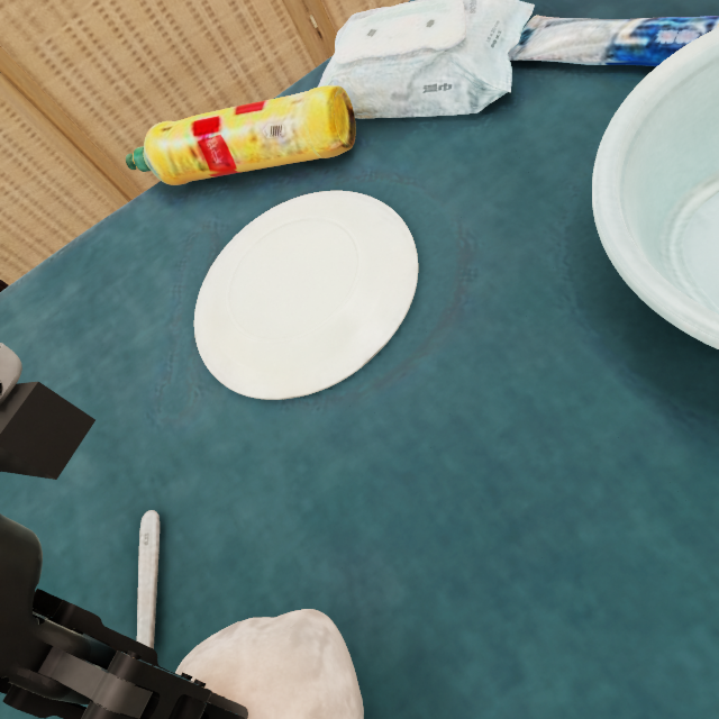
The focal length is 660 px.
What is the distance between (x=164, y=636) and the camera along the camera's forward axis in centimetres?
45.8

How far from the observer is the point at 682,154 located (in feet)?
1.48

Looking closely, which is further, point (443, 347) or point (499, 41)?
point (499, 41)

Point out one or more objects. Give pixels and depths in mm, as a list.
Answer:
- white round disc (338, 307): 512 mm
- yellow bottle (178, 163): 638 mm
- white toothbrush (146, 611): 462 mm

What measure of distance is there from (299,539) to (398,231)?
0.840ft

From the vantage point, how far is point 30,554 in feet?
0.80

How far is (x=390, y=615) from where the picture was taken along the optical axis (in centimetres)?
40.9

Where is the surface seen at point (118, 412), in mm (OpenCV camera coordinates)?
(-209, 46, 572)

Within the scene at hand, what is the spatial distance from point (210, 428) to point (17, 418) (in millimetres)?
305

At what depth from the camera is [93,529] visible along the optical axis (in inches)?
20.58

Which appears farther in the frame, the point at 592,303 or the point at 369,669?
the point at 592,303

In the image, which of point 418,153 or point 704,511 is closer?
point 704,511

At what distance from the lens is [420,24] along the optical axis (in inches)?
22.85

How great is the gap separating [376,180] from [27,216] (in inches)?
40.70

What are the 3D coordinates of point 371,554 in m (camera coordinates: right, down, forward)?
(0.008, 0.128, 0.432)

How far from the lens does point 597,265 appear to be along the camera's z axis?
1.540 ft

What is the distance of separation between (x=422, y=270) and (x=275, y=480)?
19.9cm

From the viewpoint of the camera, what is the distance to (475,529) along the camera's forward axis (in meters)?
0.41
